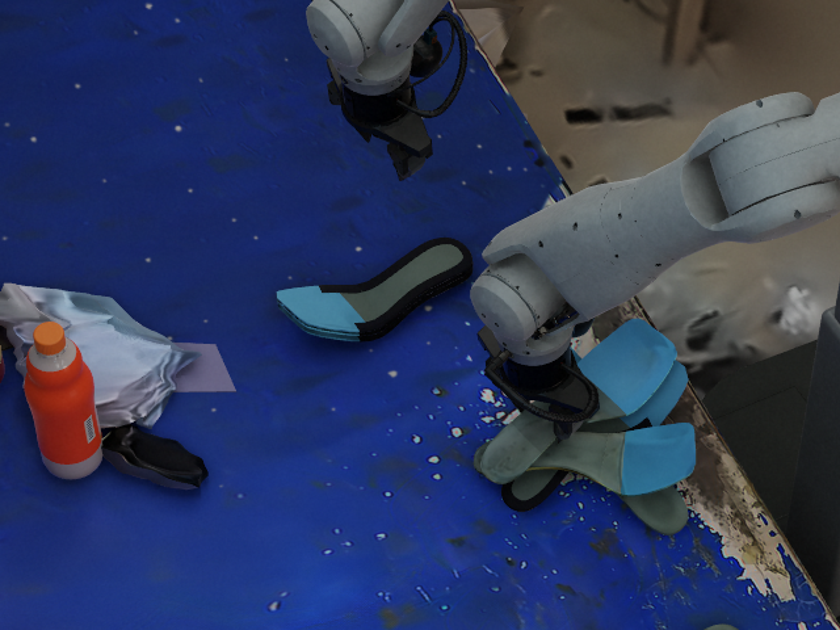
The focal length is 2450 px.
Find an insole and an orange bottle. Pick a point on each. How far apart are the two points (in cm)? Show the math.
Insole: pixel (344, 305), depth ~ 267.1 cm
Orange bottle: pixel (63, 441), depth ~ 249.1 cm
Offset across the image ~ 30.7 cm
Depth offset = 267.1 - 249.1 = 18.0 cm
Straight-line distance = sqrt(offset across the image**2 + depth offset**2) = sqrt(30.7**2 + 18.0**2) = 35.6 cm
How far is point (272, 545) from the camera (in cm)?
250.1
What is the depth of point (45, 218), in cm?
277.7
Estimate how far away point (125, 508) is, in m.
2.527
